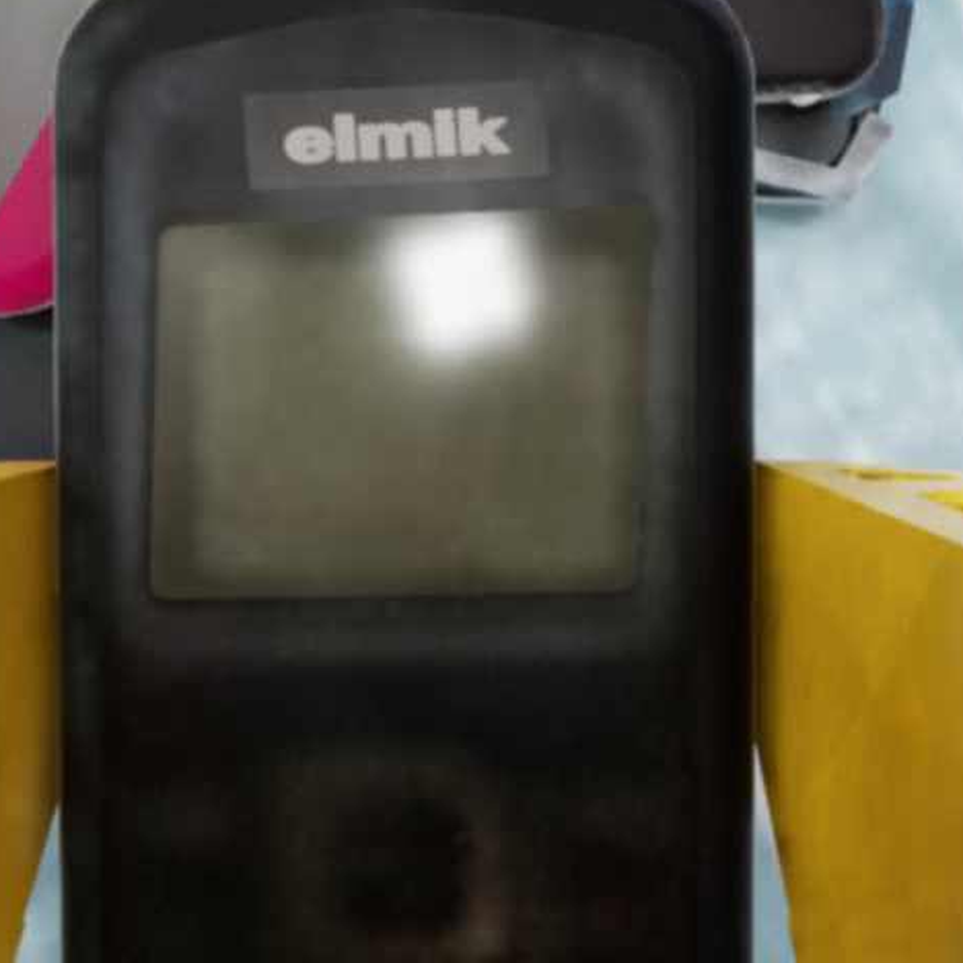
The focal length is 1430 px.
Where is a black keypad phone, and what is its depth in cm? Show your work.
Position in the image: (377, 445)
Opposite edges: (55, 442), (754, 442)
Size in the image = 754 - 55 = 699 px
True size ≈ 4.4 cm
Distance from the camera = focal length * true size / size in the image = 1430 * 4.4 / 699 = 9.0 cm
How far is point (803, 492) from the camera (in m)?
0.082
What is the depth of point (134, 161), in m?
0.088
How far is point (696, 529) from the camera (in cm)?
8.9
